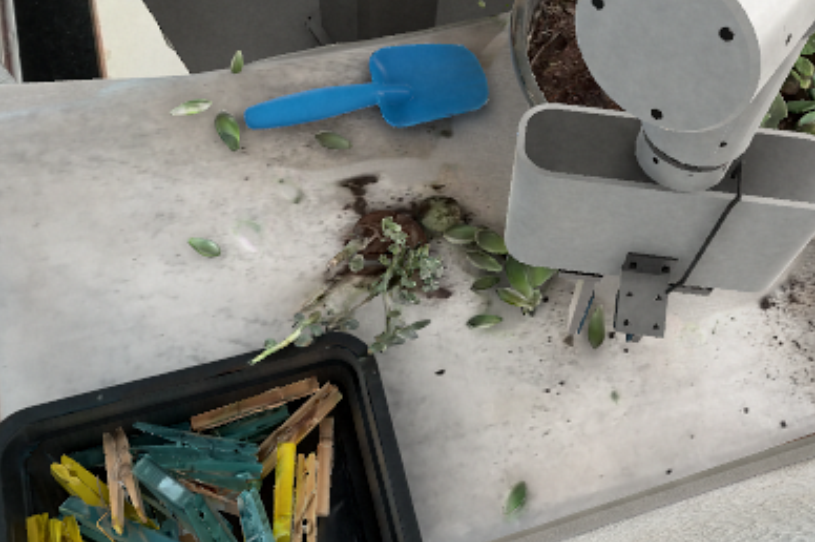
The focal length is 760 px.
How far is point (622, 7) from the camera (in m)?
0.22
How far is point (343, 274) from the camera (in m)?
0.56
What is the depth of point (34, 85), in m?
0.60
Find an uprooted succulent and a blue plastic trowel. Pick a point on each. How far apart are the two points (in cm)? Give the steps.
Uprooted succulent: pixel (391, 225), depth ≈ 48.9 cm
Blue plastic trowel: pixel (419, 91), depth ≈ 62.1 cm
Offset across the image ≈ 11.3 cm
Depth offset = 62.1 - 48.9 = 13.2 cm
Straight-line distance = √(offset across the image² + depth offset²) = √(11.3² + 13.2²) = 17.4 cm
